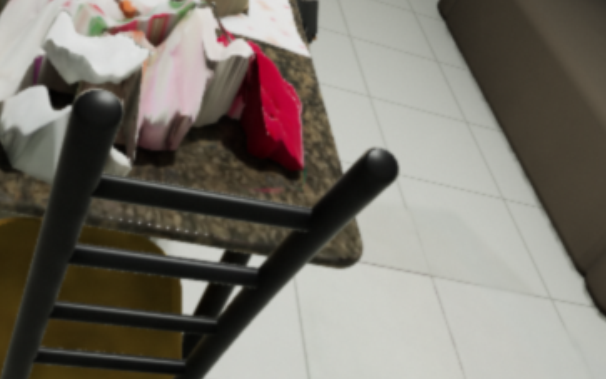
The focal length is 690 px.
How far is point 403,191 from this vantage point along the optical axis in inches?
93.40

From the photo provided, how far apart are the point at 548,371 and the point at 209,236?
154.3 cm

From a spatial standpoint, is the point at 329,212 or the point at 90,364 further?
the point at 90,364

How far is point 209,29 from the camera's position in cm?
85.2

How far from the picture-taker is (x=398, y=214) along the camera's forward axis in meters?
2.268

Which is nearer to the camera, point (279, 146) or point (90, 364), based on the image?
point (90, 364)

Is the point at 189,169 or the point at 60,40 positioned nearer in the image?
the point at 60,40

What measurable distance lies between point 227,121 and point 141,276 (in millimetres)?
284

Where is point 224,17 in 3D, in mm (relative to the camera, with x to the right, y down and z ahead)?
(-130, -285, 1133)

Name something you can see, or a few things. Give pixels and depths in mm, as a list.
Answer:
- chair (69, 326): 931 mm
- red garment (272, 111): 914 mm
- light pink garment (191, 79): 821 mm

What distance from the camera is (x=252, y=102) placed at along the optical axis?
898mm

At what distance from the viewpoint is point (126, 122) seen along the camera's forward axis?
2.678ft

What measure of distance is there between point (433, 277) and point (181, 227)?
1.459 m

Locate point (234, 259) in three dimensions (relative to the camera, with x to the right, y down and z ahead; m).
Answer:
(-0.095, 0.096, 0.952)

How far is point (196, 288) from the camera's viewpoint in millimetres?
1720

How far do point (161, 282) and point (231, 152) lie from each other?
271 mm

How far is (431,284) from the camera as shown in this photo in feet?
6.852

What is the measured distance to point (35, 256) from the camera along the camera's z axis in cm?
46.2
